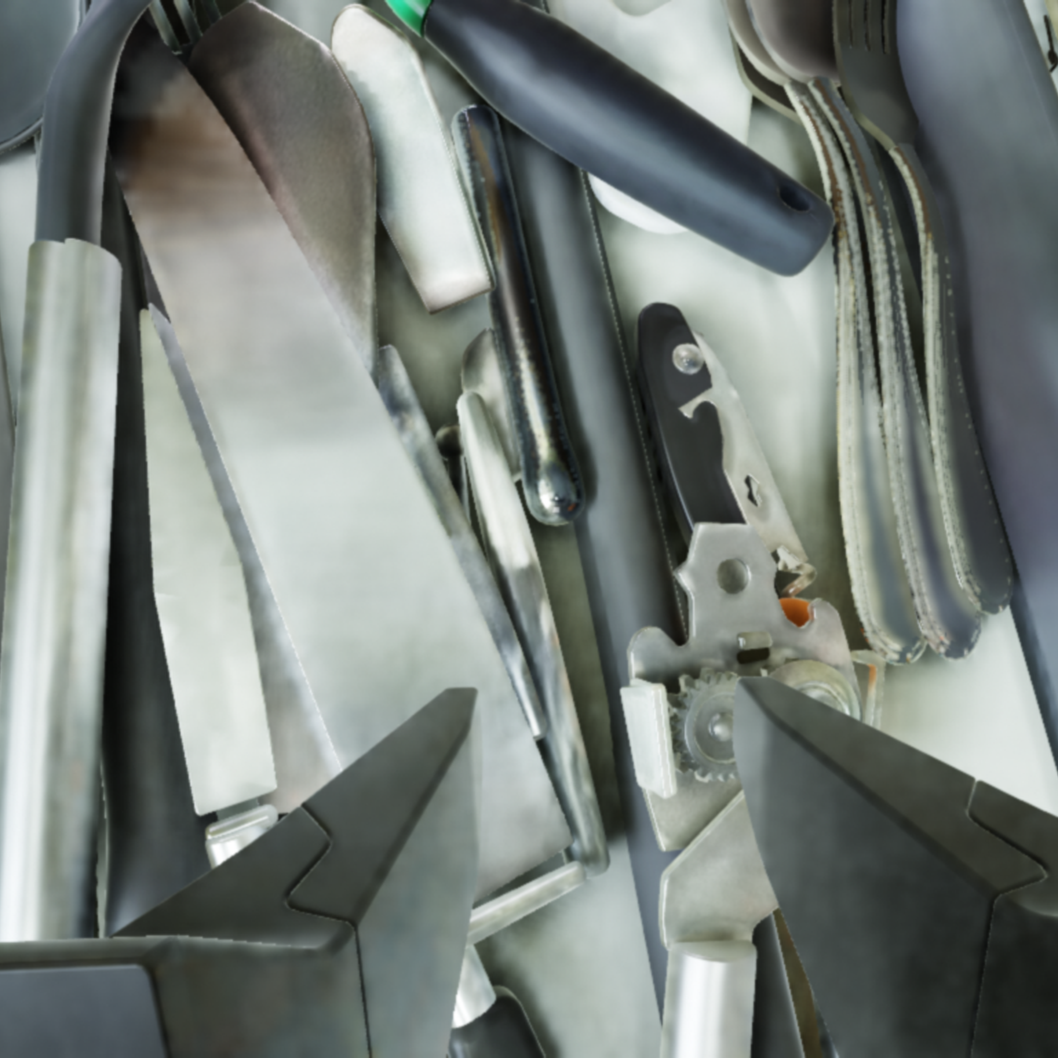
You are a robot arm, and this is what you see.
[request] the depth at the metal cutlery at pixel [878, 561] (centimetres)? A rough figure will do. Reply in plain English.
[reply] The distance between the lens and the metal cutlery at pixel [878, 561] is 20 centimetres.
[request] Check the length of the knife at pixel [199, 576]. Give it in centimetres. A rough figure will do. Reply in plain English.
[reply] Measured end to end, the knife at pixel [199, 576] is approximately 10 centimetres.
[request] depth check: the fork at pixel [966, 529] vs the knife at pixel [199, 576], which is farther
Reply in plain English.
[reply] Between the fork at pixel [966, 529] and the knife at pixel [199, 576], the greater distance from the camera belongs to the fork.
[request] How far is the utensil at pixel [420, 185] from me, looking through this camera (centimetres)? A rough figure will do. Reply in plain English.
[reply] Seen from the camera, the utensil at pixel [420, 185] lies at a depth of 19 centimetres.
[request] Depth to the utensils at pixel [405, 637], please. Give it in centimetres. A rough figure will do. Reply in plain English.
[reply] From where the picture was taken, the utensils at pixel [405, 637] is about 18 centimetres away.
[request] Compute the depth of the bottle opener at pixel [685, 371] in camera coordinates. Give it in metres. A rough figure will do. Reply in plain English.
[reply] The distance between the lens and the bottle opener at pixel [685, 371] is 0.20 metres.
